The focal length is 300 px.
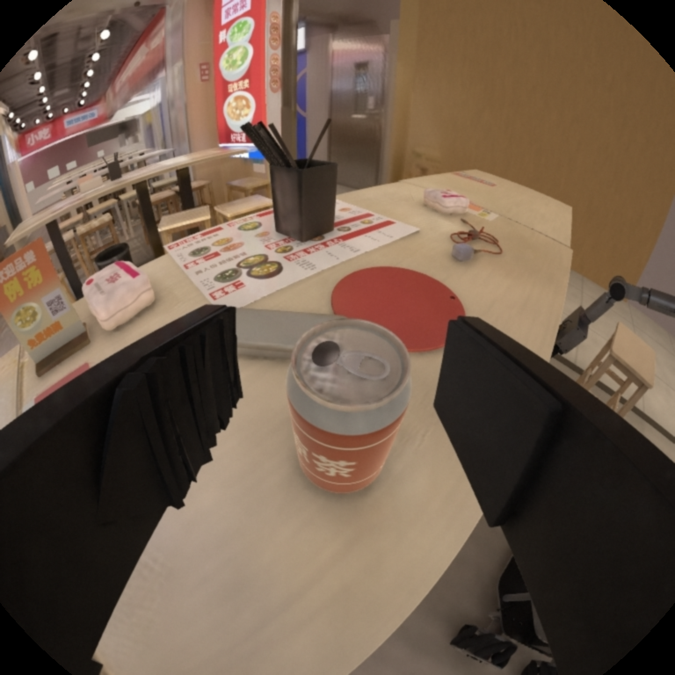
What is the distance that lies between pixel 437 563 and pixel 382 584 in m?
0.041

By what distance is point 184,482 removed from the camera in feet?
0.152

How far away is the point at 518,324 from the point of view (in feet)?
1.159

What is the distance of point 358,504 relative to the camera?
0.634 feet

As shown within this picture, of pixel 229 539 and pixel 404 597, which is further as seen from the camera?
pixel 229 539

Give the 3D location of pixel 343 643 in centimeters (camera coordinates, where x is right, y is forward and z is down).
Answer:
(0.4, 11.6, 19.5)

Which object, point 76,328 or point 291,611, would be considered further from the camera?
point 76,328

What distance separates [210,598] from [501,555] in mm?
987

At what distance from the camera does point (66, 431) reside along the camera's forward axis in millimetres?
23

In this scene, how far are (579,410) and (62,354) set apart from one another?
0.462 metres

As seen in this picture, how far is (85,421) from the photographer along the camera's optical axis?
0.086 feet

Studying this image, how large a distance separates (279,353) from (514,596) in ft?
2.647

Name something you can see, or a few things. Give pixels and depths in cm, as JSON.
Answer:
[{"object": "paper menu mat", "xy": [229, 264], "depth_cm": 43.4}, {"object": "menu stand card", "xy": [30, 306], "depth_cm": 22.2}, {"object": "pink white tissue pack", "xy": [107, 303], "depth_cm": 29.3}, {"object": "drink can", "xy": [330, 403], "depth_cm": 12.0}]

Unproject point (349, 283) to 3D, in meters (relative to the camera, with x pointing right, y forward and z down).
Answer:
(0.016, 0.393, -0.073)

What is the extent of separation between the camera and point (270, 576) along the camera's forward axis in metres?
0.150

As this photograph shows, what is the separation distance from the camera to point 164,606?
0.119 m

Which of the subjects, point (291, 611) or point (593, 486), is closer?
point (593, 486)

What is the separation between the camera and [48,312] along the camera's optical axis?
248mm
